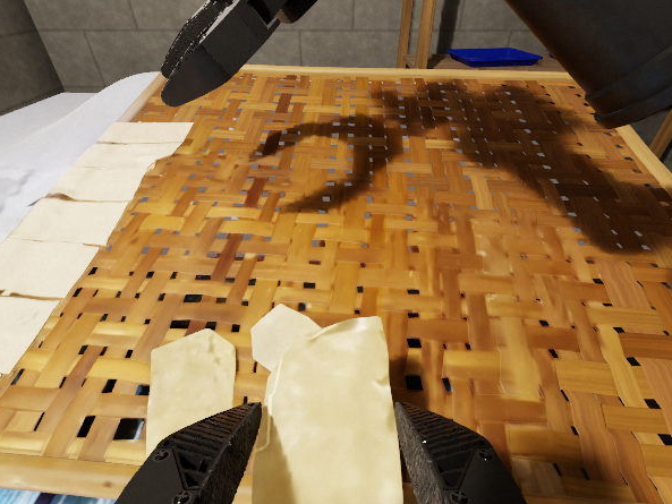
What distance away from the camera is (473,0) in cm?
142.9

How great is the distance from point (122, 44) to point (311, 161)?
1698 millimetres

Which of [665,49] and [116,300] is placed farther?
[116,300]

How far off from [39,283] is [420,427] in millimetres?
387

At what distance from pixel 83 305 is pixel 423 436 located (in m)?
0.34

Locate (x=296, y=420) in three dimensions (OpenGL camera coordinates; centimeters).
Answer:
(-2.0, -8.4, -17.7)

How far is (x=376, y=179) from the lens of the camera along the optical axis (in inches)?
16.76

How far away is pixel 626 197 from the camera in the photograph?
1.295ft

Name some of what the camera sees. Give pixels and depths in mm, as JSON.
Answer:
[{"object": "flat dough sheet", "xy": [311, 418], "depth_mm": 178}, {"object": "woven bamboo tray", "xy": [525, 384], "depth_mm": 278}]

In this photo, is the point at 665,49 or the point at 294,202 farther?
the point at 294,202

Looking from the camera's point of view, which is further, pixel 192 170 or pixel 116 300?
pixel 192 170

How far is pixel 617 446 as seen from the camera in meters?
0.25

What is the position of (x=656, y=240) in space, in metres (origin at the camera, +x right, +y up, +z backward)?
(0.341, 0.013, -0.357)

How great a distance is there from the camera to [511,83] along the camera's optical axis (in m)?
0.56

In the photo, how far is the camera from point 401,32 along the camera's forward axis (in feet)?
4.82

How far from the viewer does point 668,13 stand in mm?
151

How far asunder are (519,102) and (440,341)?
1.430 ft

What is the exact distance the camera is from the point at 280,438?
6.77 inches
